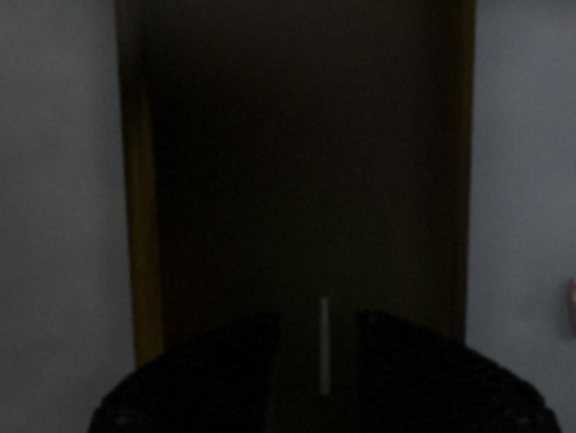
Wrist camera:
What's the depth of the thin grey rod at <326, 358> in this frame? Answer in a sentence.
The depth is 0.223 m.
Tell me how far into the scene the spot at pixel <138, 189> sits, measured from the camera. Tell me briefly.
Estimated at 0.196 m.
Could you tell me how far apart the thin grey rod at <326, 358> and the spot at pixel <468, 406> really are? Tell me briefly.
roughly 0.065 m
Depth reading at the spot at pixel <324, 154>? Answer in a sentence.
Its depth is about 0.214 m.
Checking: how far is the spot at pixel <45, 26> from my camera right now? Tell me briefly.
0.215 m.
